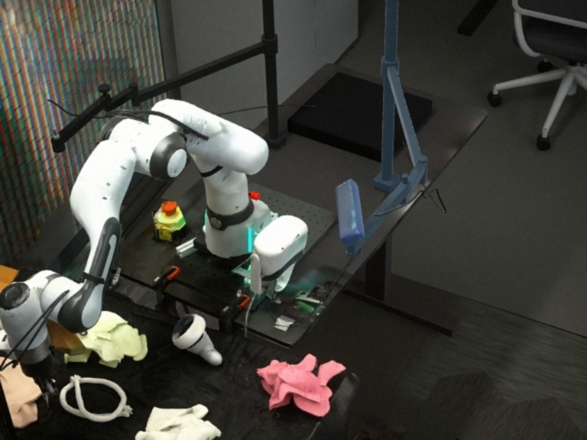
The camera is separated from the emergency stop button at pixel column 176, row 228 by 3.19 metres.
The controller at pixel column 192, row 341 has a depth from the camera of 2.78 metres.
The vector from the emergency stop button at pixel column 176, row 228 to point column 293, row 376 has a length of 0.67 metres.
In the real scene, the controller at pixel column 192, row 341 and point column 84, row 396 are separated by 0.30 metres, point to point.
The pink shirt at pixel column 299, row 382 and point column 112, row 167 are 0.67 metres apart.
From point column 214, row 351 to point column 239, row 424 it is 0.21 metres.
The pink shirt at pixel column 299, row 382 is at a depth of 2.71 metres.
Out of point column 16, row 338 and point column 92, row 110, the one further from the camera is point column 92, row 110.
